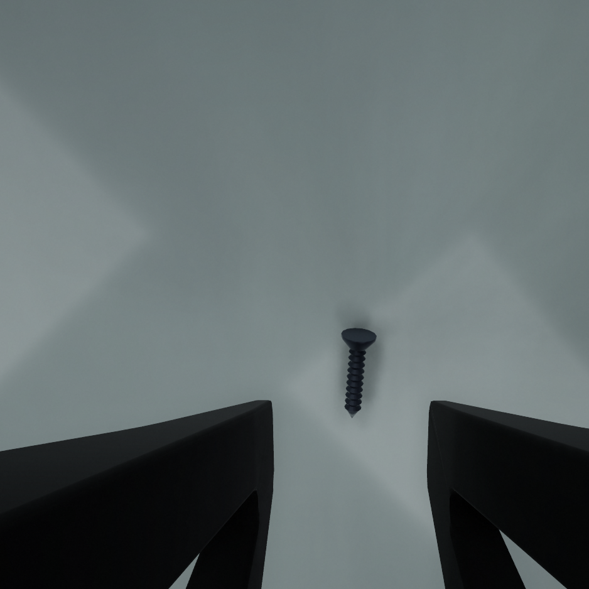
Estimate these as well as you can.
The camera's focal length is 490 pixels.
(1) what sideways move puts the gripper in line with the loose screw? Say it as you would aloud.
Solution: two millimetres right
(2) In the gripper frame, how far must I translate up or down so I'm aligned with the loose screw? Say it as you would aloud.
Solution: nine millimetres up
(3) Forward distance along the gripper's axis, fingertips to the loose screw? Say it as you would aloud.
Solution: twenty millimetres
